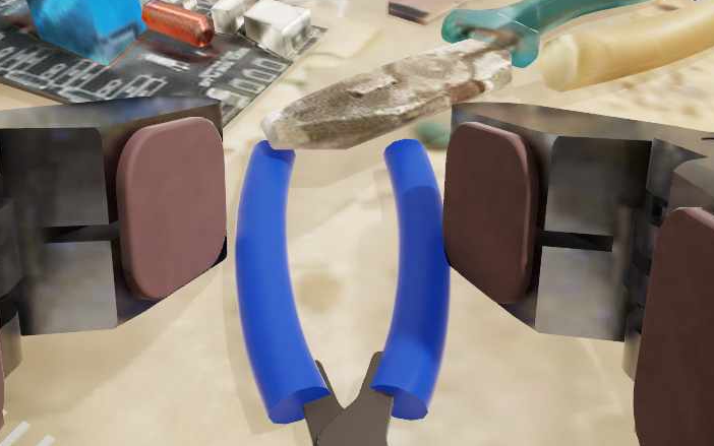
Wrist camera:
The distance from the camera to the surface at column 526, row 218 is 4.2 inches.
The depth of the blue handled side cutters at column 425, row 269 is 5.4 inches.
Checking the surface at column 498, row 32 against the surface at column 16, row 114, the farther from the camera turns out to be the surface at column 498, row 32.
The vector from the surface at column 634, row 277 to the blue handled side cutters at column 425, row 269 has a length of 1.9 inches.
Of the surface at column 592, row 140 and the surface at column 153, row 98, the camera is farther from the surface at column 153, row 98.
